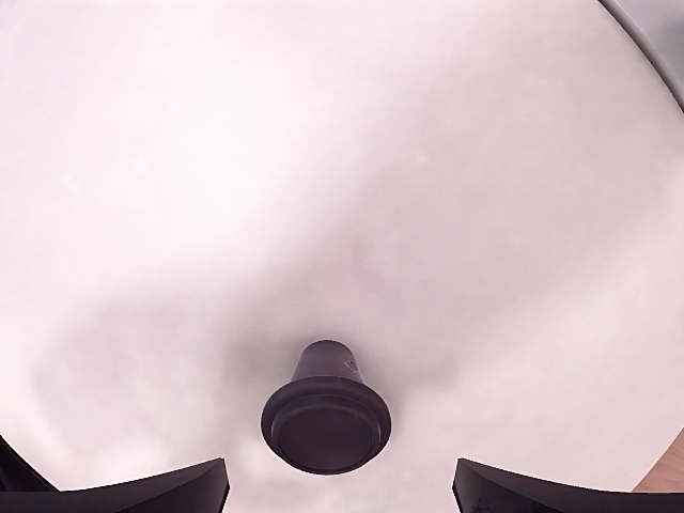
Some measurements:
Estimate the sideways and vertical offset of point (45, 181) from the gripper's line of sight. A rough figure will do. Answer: 14 centimetres left and 9 centimetres up, then it's aligned.
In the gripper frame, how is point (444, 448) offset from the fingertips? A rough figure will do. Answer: In the end effector's own frame, reaching point (444, 448) takes a move of 5 centimetres right, 4 centimetres down and 6 centimetres forward.
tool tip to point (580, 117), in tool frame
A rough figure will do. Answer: Point (580, 117) is 10 centimetres right, 11 centimetres up and 4 centimetres forward.
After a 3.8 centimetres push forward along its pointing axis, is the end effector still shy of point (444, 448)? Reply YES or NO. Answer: YES.
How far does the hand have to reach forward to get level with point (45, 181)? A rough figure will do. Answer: Approximately 4 centimetres.
